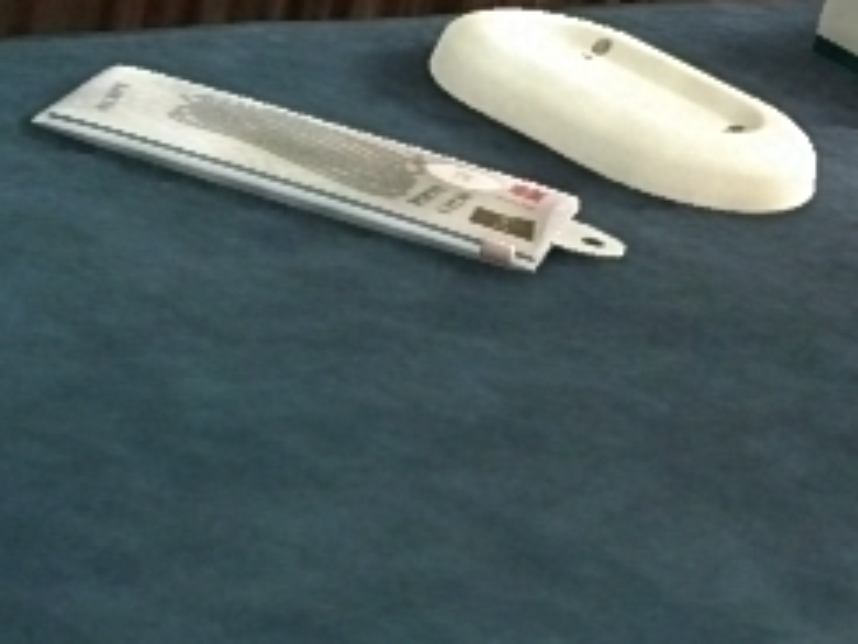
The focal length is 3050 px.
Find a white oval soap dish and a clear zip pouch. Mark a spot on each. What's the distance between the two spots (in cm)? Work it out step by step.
White oval soap dish: pixel (684, 145), depth ~ 114.1 cm
Clear zip pouch: pixel (313, 159), depth ~ 105.6 cm
Gap in the image plane ~ 12.6 cm
Depth gap = 114.1 - 105.6 = 8.5 cm
Total distance = sqrt(gap in the image plane**2 + depth gap**2) = sqrt(12.6**2 + 8.5**2) = 15.2 cm
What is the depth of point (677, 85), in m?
1.22
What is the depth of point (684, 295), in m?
1.05
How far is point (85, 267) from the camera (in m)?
0.94
